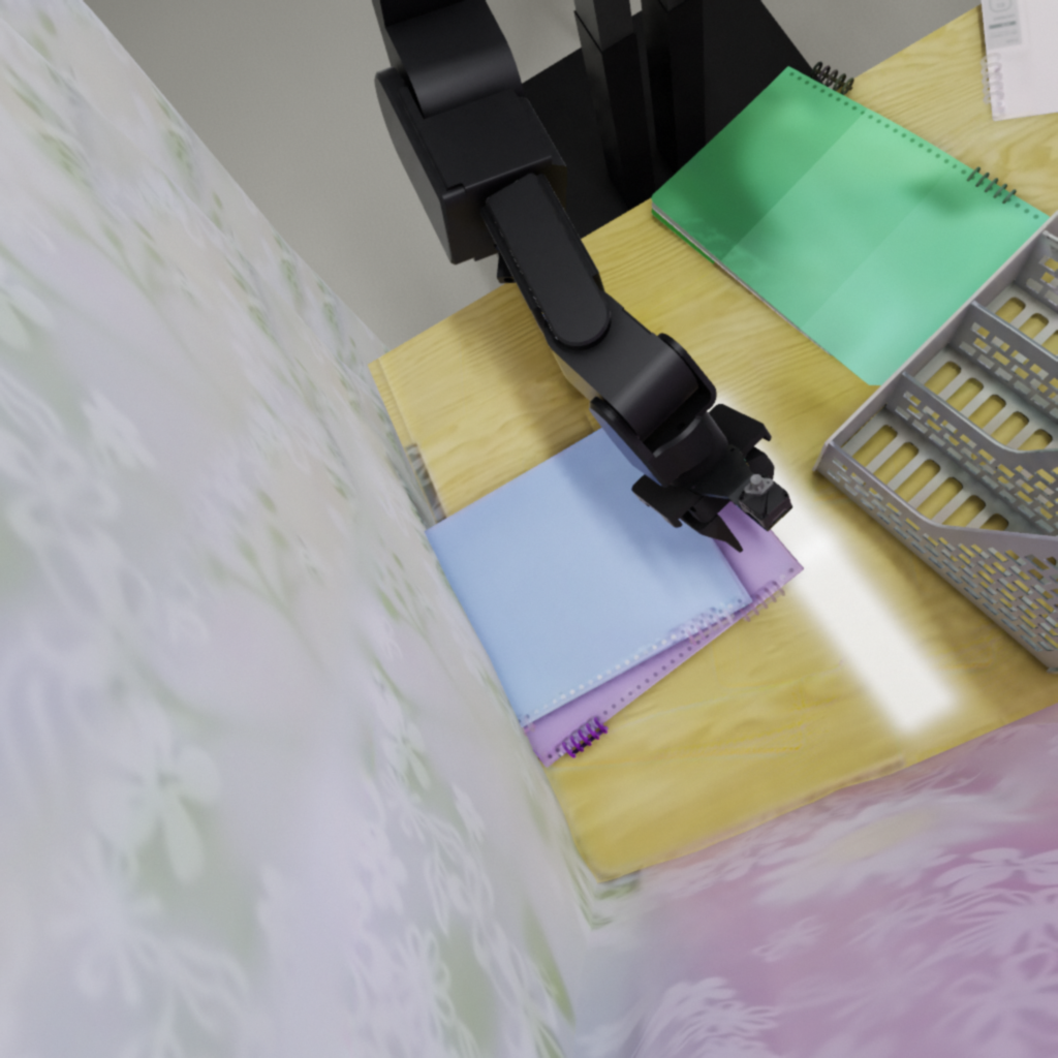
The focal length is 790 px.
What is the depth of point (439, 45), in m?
0.63
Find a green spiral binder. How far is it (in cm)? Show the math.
Pixel: (885, 197)
Endpoints: (771, 308), (909, 131)
Apparent size = sqrt((909 - 771)^2 + (308 - 131)^2) = 224 px
Actual size ≈ 21.2 cm
Depth = focal length * actual size / apparent size = 790 * 21.2 / 224 = 74.8 cm
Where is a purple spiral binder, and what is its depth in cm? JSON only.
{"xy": [567, 725], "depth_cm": 72.4}
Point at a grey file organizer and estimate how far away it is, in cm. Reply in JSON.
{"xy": [1024, 273], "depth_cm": 68.5}
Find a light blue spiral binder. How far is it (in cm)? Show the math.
Pixel: (618, 593)
Endpoints: (524, 473), (636, 665)
Apparent size = sqrt((636 - 524)^2 + (665 - 473)^2) = 222 px
Actual size ≈ 21.1 cm
Depth = focal length * actual size / apparent size = 790 * 21.1 / 222 = 75.1 cm
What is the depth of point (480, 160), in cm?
60.1
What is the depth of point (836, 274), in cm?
74.4
